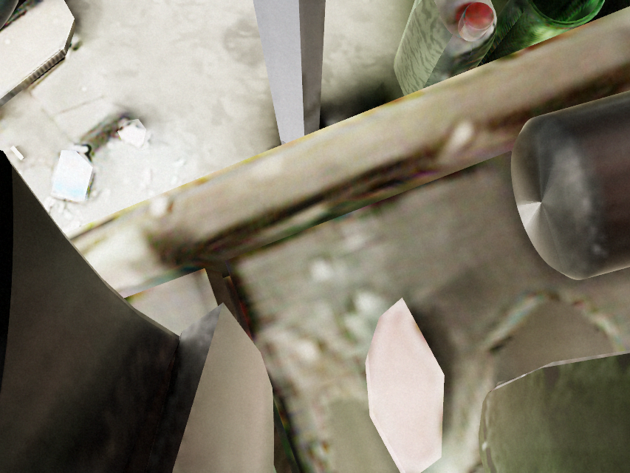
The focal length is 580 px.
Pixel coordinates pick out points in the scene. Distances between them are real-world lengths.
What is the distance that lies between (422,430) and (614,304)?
0.043 meters

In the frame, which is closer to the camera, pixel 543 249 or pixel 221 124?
pixel 543 249

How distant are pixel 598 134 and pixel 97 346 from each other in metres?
0.082

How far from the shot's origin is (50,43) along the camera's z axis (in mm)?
880

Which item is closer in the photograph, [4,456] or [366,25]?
[4,456]

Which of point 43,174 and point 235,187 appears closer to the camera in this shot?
point 235,187

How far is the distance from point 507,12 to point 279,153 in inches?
26.73

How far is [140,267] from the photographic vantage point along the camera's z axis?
0.422ft

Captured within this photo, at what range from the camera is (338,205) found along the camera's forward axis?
0.130 m

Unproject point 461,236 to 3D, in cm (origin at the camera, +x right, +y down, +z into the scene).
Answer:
(2.8, 0.0, 11.0)

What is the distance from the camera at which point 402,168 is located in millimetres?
131

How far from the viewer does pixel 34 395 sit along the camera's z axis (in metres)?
0.017

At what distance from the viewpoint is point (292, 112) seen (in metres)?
0.681

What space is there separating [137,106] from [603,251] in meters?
0.886

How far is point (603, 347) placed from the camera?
0.108 meters

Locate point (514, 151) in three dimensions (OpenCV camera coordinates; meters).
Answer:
(0.035, -0.015, 0.102)

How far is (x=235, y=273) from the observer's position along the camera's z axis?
10.9cm
